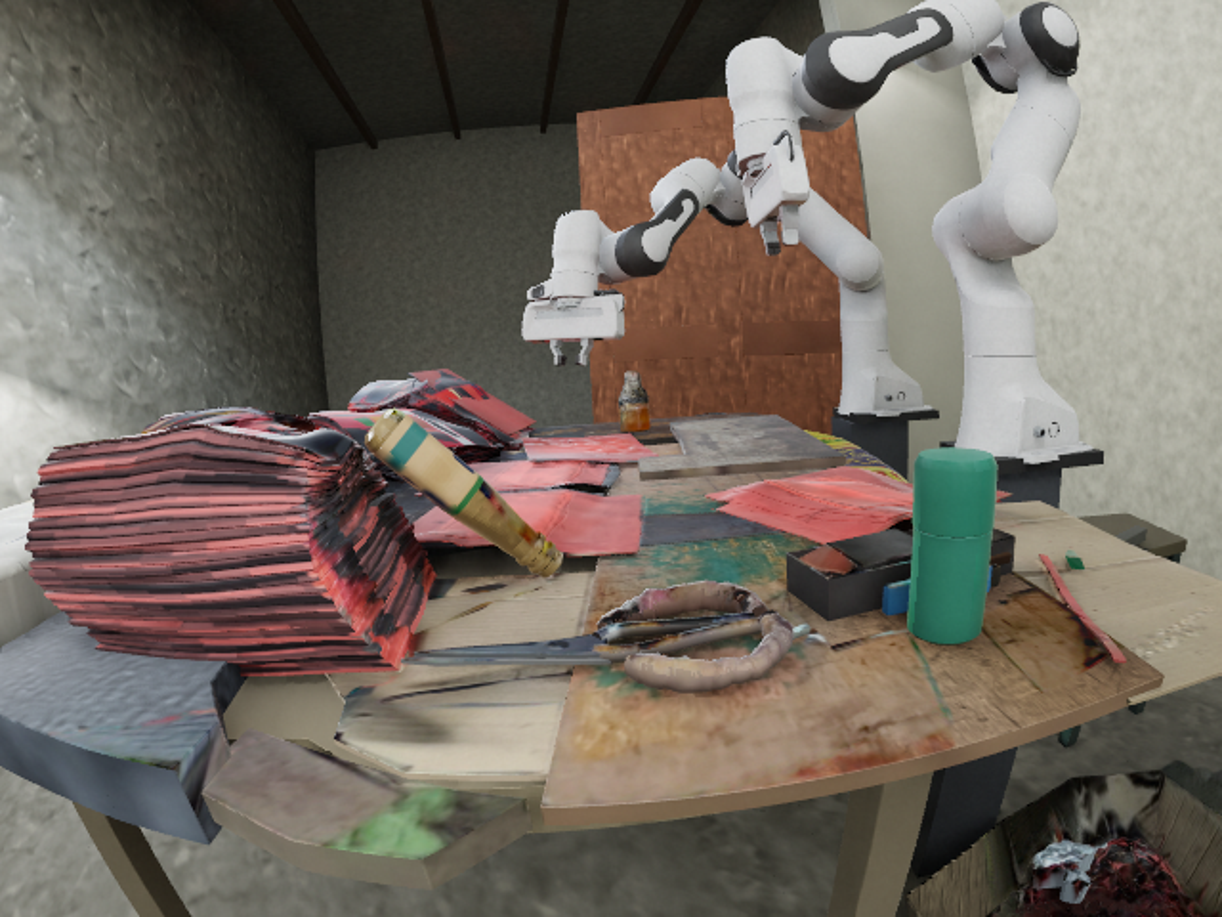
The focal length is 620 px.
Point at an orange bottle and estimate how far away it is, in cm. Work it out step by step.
Pixel: (629, 398)
Opposite edges: (631, 374), (635, 431)
Size in pixels = √((635 − 631)² + (431 − 374)²) = 57 px
Actual size ≈ 11.6 cm
Distance = focal length × actual size / size in pixels = 620 × 11.6 / 57 = 126.2 cm
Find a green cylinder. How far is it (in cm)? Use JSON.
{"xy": [944, 614], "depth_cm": 31.6}
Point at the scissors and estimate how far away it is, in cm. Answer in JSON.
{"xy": [650, 658], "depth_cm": 32.1}
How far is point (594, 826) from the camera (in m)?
0.266
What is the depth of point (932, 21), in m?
0.604
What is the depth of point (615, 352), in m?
2.364
